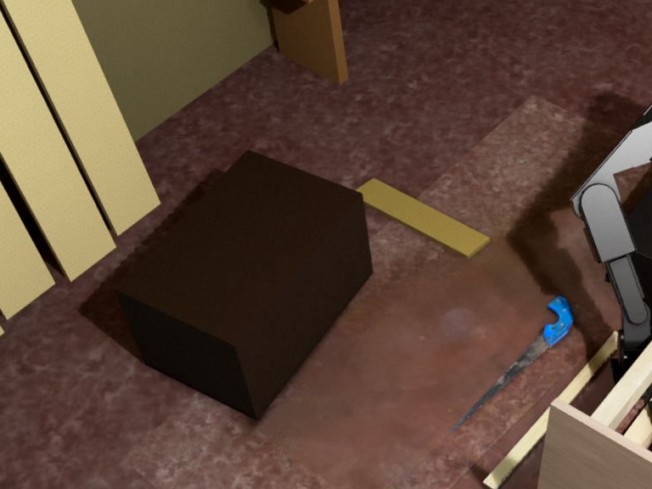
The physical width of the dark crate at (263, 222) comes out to 2.0 feet.
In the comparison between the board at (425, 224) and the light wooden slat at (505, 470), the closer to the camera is the light wooden slat.
